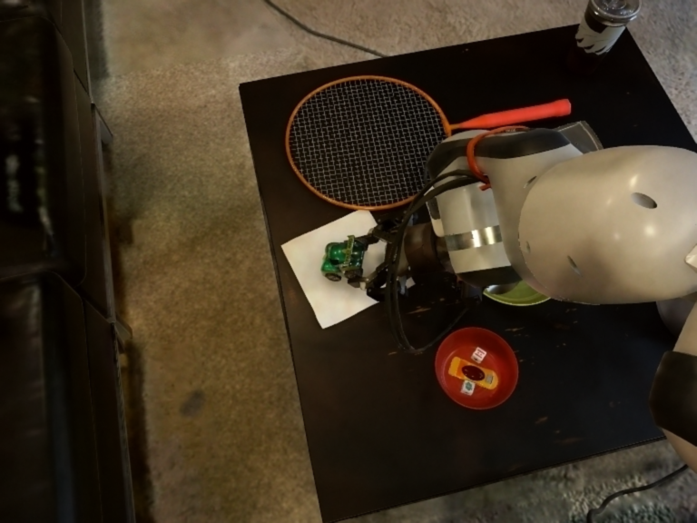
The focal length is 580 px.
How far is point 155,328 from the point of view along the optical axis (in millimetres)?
1328

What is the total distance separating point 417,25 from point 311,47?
325 millimetres

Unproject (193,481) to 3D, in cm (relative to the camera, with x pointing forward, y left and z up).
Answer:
(118.8, 31.5, -44.8)

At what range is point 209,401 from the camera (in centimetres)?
125.7

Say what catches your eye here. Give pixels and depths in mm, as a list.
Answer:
- small toy car (465,372): 861 mm
- cup (586,44): 1067 mm

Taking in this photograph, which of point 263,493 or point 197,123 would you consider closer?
point 263,493

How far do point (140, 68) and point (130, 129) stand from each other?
21.2 cm

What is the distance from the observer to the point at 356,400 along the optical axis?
861 mm

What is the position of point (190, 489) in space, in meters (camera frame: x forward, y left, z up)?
(1.181, 0.321, -0.463)

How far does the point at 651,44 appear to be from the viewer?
1701mm

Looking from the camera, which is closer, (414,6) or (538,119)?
(538,119)

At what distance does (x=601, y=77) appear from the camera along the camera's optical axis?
1.133 meters

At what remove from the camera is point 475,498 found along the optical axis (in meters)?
1.176

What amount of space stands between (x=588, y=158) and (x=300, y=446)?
98.7 centimetres

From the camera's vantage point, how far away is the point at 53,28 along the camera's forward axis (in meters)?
1.211

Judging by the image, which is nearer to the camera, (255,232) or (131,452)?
(131,452)

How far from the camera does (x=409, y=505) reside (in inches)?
46.08

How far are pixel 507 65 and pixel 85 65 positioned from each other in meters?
1.049
